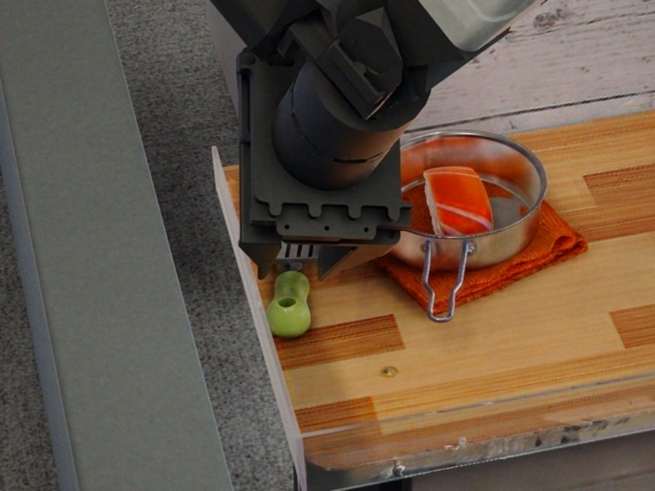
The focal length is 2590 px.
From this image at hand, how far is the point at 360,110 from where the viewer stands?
1152 mm

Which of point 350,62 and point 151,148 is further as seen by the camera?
point 151,148

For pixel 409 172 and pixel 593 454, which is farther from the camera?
pixel 409 172

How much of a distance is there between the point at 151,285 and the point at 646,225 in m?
0.440

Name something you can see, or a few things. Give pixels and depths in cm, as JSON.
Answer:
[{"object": "silver metal pan", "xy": [509, 160], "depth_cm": 142.8}]

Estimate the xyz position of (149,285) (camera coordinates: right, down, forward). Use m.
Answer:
(-0.072, 0.016, 1.054)

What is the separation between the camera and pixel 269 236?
4.234ft

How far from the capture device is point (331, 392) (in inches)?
52.06

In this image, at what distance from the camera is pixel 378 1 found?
1122 mm

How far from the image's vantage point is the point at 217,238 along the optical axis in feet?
7.750

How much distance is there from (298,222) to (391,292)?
124 mm

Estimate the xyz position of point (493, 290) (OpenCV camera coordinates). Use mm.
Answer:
(88, 24, 1376)

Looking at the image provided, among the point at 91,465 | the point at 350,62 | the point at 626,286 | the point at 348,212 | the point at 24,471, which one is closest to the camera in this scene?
the point at 91,465

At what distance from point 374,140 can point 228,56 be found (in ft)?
4.085

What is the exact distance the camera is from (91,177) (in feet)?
3.663

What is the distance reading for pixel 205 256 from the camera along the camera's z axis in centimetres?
234.2

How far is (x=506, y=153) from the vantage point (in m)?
1.426
